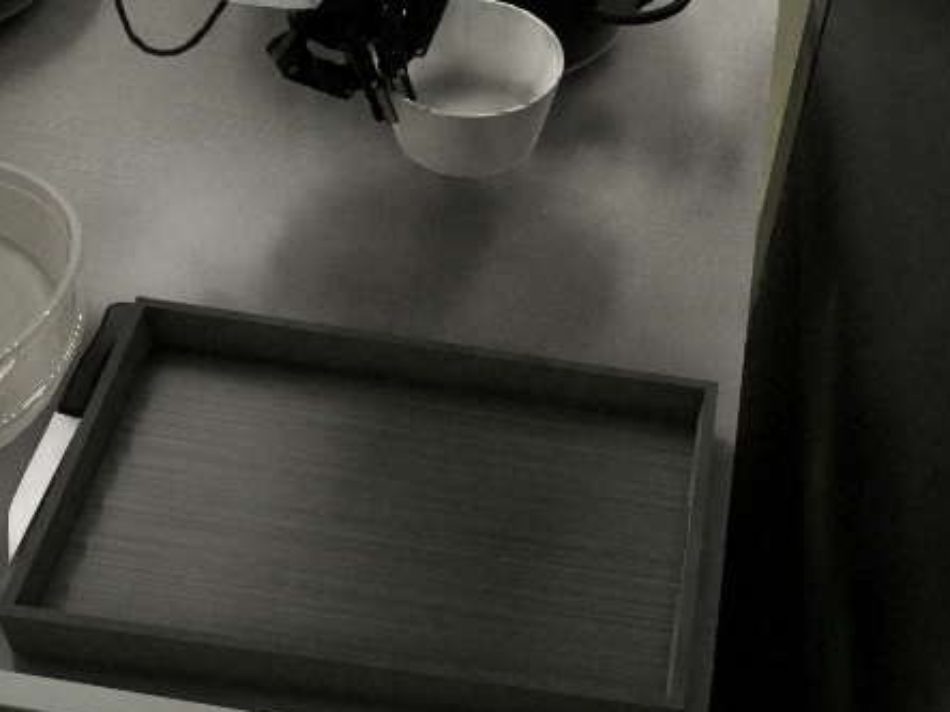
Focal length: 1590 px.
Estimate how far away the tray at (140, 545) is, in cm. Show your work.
True size ≈ 38.4 cm
Edges: (58, 472), (698, 559)
Size in the image = √((698 − 58)² + (559 − 472)²) = 646 px
Distance = focal length × true size ÷ size in the image = 1590 × 38.4 ÷ 646 = 94.5 cm
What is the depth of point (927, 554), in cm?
80.8
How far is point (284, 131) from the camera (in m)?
1.192
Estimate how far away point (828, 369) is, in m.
1.121
